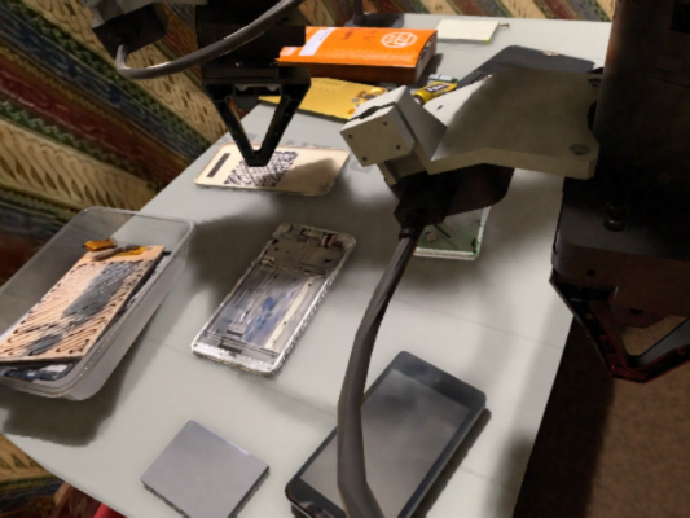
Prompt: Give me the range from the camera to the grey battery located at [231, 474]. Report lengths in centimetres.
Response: approx. 29.8 cm

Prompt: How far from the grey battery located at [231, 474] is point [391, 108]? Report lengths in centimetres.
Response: approx. 22.3 cm

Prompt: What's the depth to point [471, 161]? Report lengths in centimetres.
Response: approx. 17.2 cm

